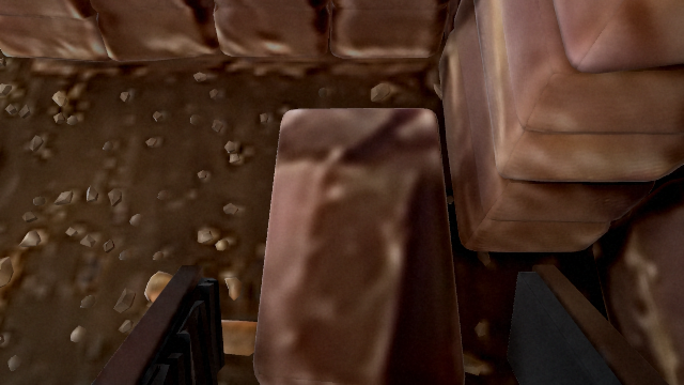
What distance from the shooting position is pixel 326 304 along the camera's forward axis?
0.282ft

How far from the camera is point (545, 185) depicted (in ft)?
0.30

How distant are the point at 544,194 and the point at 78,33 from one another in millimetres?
120

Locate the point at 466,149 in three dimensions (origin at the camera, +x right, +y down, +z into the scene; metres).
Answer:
(0.029, -0.010, 0.115)

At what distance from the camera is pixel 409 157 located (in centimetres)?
9.7

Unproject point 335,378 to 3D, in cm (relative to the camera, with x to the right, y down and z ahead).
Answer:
(-0.1, 3.0, 8.1)

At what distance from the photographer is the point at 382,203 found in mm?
94

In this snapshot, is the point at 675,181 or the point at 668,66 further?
the point at 675,181

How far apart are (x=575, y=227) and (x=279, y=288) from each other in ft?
0.21

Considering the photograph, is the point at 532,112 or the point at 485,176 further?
the point at 485,176

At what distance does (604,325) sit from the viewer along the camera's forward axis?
72mm

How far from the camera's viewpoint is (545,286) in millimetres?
83

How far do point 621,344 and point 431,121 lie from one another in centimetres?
5.3

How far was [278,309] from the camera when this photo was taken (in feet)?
0.28

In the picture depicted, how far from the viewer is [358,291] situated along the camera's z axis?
0.09 metres

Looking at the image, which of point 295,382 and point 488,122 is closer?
point 295,382

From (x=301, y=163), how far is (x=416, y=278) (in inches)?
1.27
